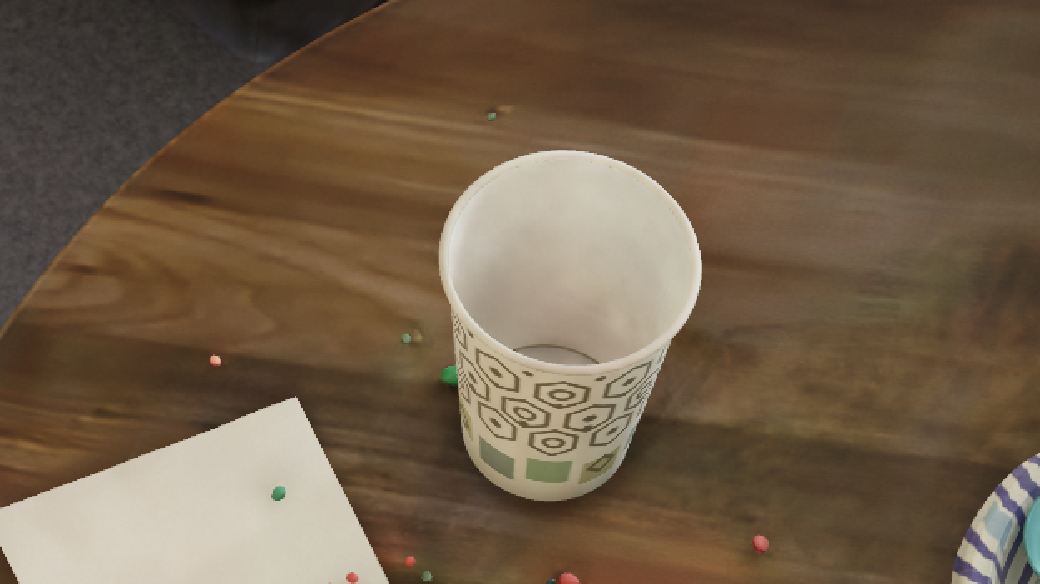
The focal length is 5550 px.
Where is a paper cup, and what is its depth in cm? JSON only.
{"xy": [551, 245], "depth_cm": 195.2}
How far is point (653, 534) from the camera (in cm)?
197.5
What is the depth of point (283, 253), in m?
2.026
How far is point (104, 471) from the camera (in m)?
1.979
